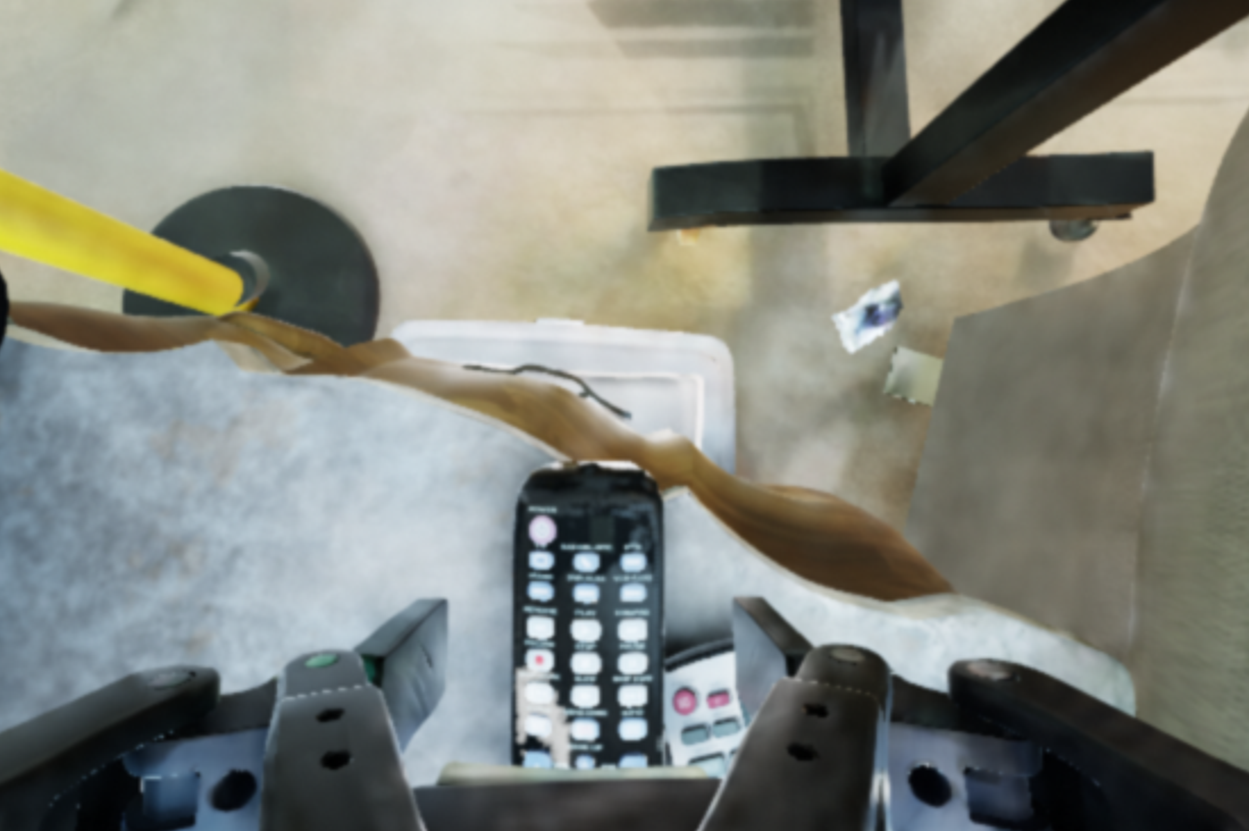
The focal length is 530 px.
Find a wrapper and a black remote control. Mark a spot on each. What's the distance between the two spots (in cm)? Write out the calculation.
Wrapper: at (884, 300), depth ~ 75.5 cm
Black remote control: at (584, 652), depth ~ 15.8 cm
Gap across the image ~ 44.5 cm
Depth gap = 75.5 - 15.8 = 59.7 cm
Total distance = sqrt(gap across the image**2 + depth gap**2) = sqrt(44.5**2 + 59.7**2) = 74.5 cm
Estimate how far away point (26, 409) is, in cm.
19.2
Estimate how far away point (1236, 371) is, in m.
0.19
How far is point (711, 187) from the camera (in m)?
0.65
